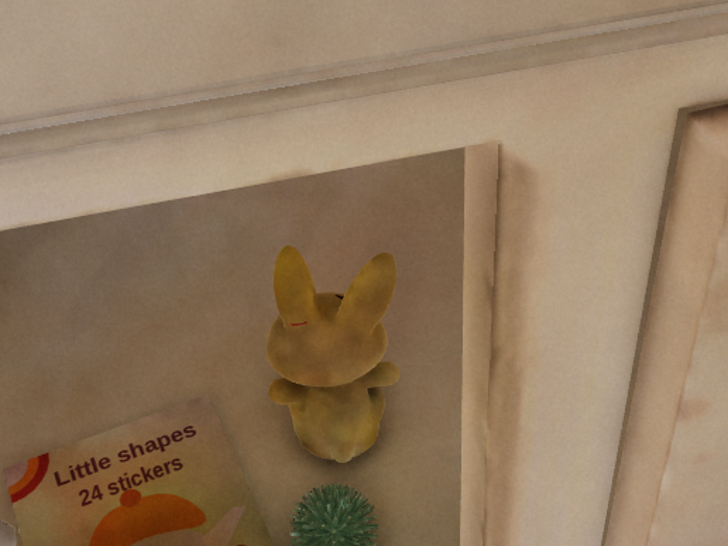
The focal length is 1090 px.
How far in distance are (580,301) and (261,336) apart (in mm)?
314

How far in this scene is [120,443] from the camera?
0.540 metres

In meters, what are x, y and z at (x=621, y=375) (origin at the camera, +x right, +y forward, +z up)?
(0.077, 0.327, -0.031)

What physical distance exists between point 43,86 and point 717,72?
154 mm

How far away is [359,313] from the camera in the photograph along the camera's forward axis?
469mm

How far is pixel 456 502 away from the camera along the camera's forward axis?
51.1 cm

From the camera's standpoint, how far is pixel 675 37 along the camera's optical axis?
234mm

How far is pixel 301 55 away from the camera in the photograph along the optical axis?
19.3 centimetres

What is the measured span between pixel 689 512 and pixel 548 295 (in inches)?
4.05

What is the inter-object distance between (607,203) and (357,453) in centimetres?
27.9

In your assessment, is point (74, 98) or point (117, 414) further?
point (117, 414)

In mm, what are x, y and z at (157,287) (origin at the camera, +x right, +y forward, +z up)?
(-117, 621, -8)

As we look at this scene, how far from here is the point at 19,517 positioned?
51.3 centimetres

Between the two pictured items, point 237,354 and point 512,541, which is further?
point 237,354

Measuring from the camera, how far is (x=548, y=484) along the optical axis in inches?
14.11

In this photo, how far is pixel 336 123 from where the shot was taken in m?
0.240

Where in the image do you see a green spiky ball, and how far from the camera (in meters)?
(335, 529), 0.466 meters

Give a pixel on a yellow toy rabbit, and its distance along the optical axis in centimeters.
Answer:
(339, 378), 48.8 centimeters

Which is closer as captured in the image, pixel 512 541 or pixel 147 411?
pixel 512 541
